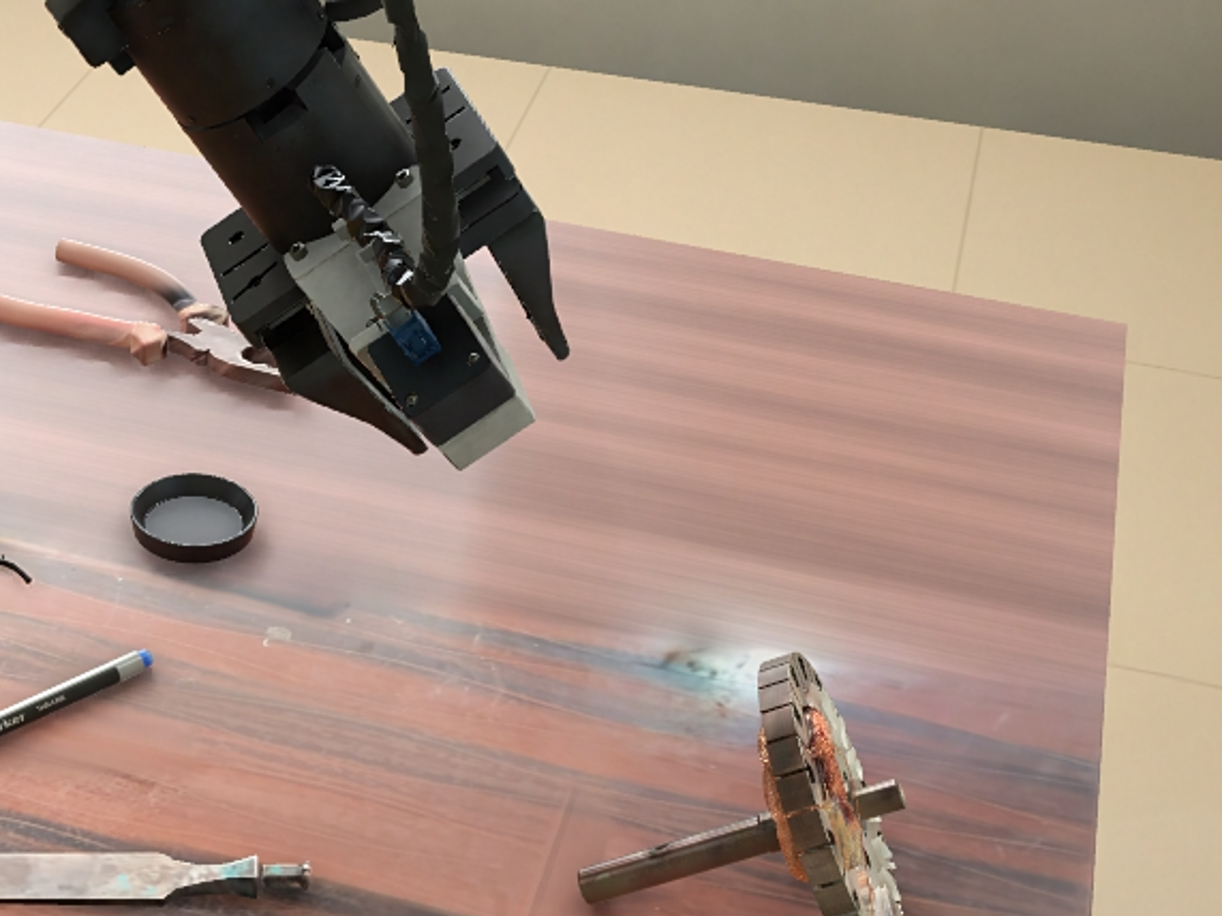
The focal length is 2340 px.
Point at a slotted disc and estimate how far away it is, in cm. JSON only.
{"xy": [812, 756], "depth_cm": 86.7}
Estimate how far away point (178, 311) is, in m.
1.29
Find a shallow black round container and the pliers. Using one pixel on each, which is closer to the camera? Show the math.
Shallow black round container: at (217, 531), depth ≈ 113.5 cm
Pliers: at (210, 337), depth ≈ 126.1 cm
Comparison: 113.5 < 126.1
Answer: shallow black round container
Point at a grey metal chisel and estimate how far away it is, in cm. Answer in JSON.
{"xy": [13, 876], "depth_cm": 94.3}
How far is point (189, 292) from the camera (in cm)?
129.7
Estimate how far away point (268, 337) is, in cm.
77.1
